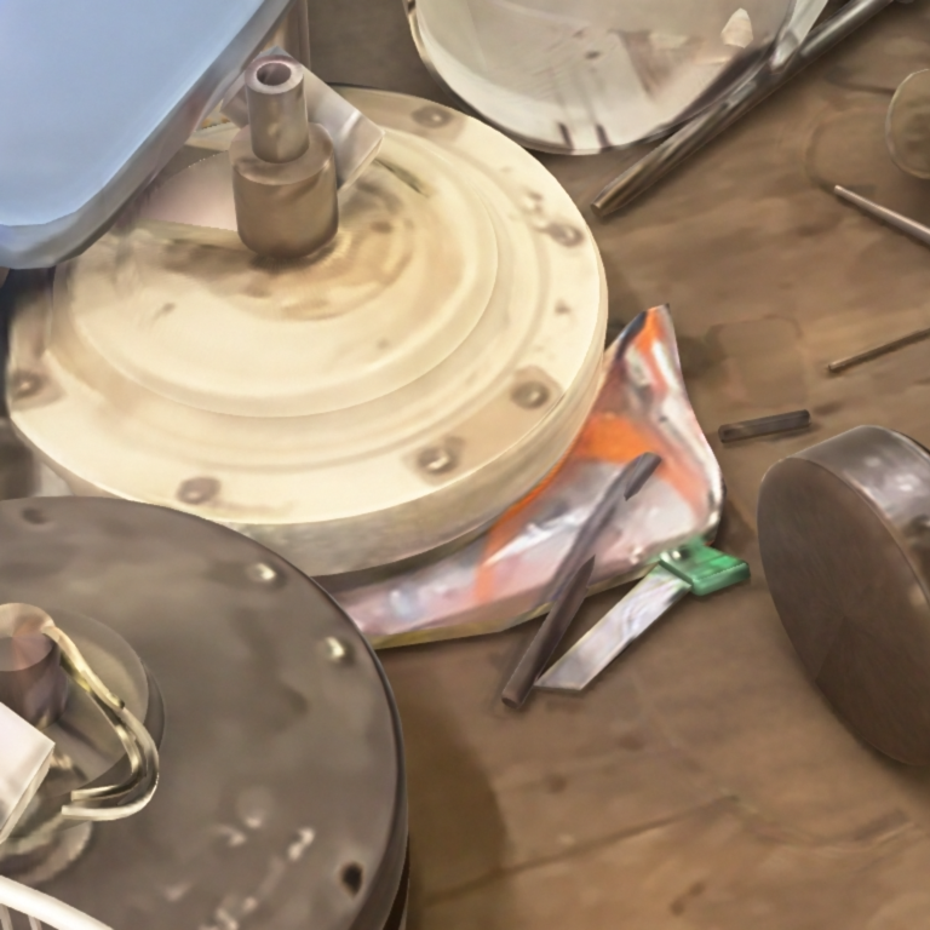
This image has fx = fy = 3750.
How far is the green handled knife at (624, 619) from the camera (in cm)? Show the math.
True span ≈ 6.4 cm
Edges: (537, 679), (724, 552)
Apparent span = √((724 - 537)² + (679 - 552)²) = 226 px
Distance = focal length · true span / apparent span = 3750 · 6.4 / 226 = 106.2 cm
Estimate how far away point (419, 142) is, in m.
1.06
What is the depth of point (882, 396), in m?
1.05
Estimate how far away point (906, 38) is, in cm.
115.6
